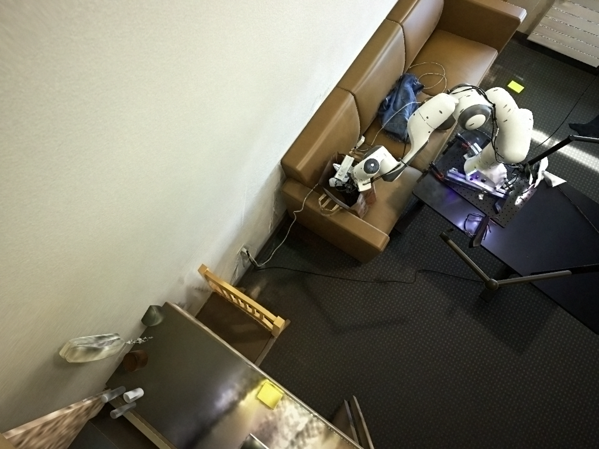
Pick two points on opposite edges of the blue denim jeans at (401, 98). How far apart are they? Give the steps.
Real size ~ 44.1 cm
Edge pixels: (387, 136), (411, 73)
Size in the image = sqrt((411 - 387)**2 + (136 - 73)**2) = 67 px
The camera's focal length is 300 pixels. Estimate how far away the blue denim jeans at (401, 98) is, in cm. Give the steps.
Distance = focal length * real size / size in the image = 300 * 44.1 / 67 = 197.5 cm
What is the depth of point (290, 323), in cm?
227.1
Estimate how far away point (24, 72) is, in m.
0.495
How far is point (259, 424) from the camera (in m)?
1.240
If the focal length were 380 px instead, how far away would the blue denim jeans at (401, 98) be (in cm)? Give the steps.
Distance = focal length * real size / size in the image = 380 * 44.1 / 67 = 250.1 cm
